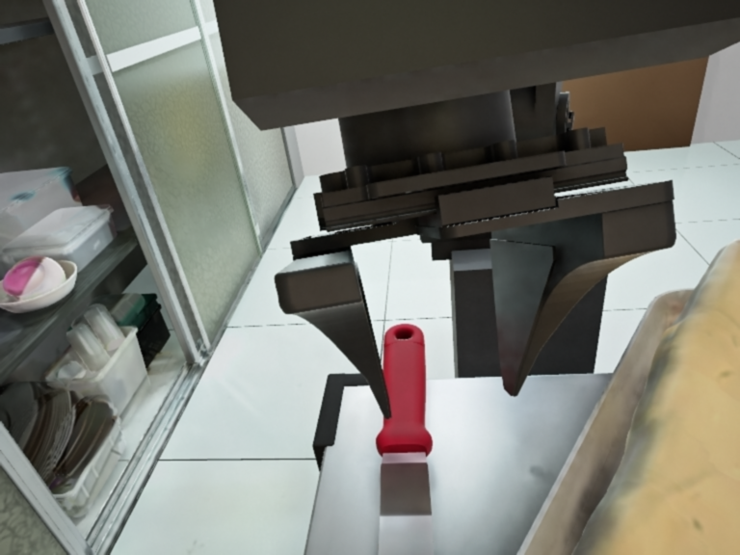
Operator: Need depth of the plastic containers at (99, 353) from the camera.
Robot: 58.6 inches
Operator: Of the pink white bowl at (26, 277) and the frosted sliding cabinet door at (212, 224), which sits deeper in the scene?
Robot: the frosted sliding cabinet door
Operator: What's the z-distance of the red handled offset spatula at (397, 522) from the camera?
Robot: 10.5 inches
